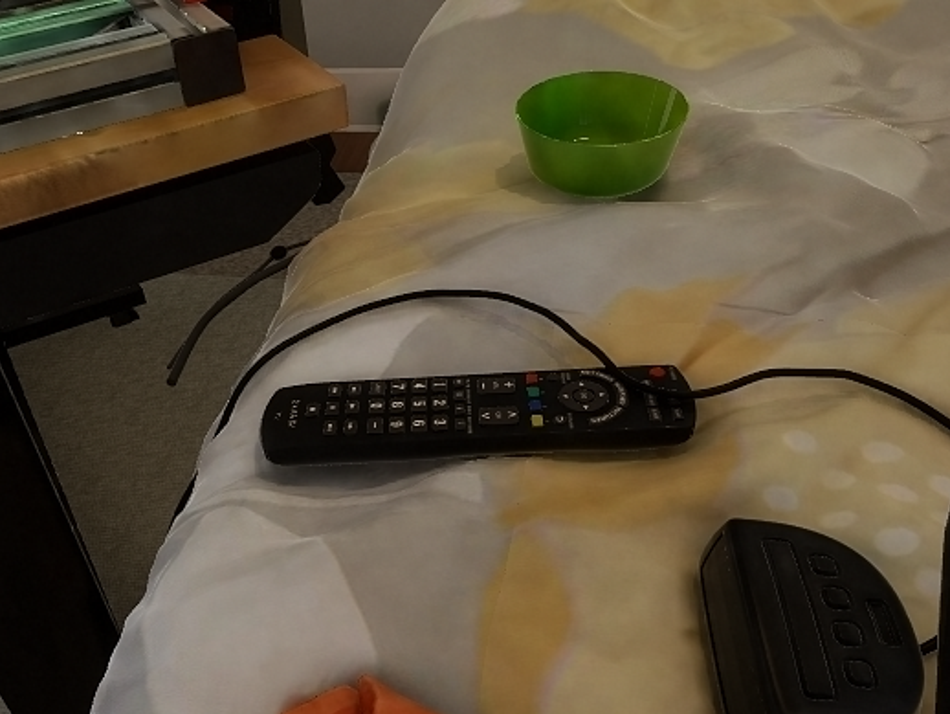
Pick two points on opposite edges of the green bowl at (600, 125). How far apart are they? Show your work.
True size ≈ 10.6 cm
Edge pixels: (520, 134), (680, 134)
Apparent size = 680 - 520 = 160 px
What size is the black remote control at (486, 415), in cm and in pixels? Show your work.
True size ≈ 21.2 cm
Edge pixels: (260, 426), (695, 405)
Apparent size = √((695 - 260)² + (426 - 405)²) = 436 px
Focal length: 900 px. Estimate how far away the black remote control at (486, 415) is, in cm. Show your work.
Distance from the camera = focal length · true size / apparent size = 900 · 21.2 / 436 = 43.8 cm
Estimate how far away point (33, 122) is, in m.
0.513
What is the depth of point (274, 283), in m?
1.785
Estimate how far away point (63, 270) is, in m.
0.550
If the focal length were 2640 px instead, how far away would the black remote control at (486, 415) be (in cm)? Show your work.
Distance from the camera = focal length · true size / apparent size = 2640 · 21.2 / 436 = 128.4 cm
